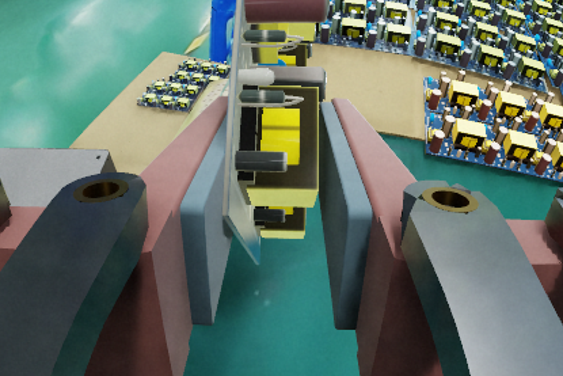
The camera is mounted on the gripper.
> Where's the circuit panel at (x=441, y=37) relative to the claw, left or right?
right
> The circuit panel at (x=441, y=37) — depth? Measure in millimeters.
365 mm
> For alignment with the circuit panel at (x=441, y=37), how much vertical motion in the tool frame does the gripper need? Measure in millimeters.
up: 9 mm
